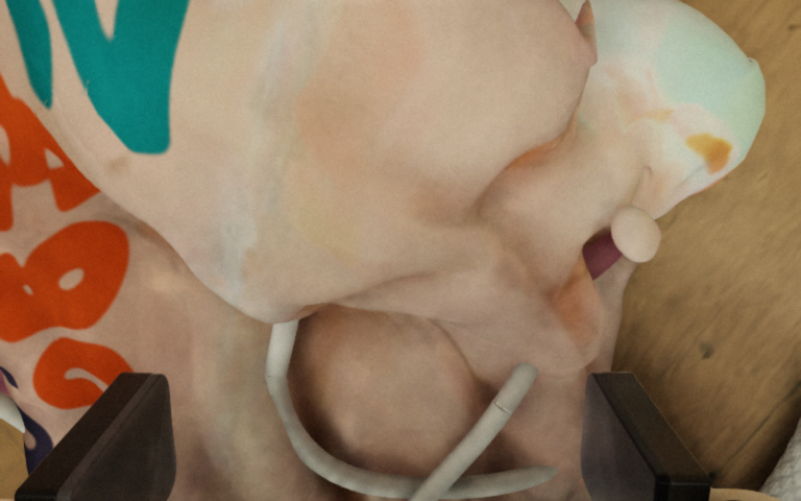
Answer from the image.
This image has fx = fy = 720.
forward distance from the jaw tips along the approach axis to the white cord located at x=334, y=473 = 3 centimetres.
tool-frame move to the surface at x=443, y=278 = 1 centimetre right, 2 centimetres up and 1 centimetre forward.
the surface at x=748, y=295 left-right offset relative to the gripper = 11 centimetres right.
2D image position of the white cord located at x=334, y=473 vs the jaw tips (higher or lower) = Lower.
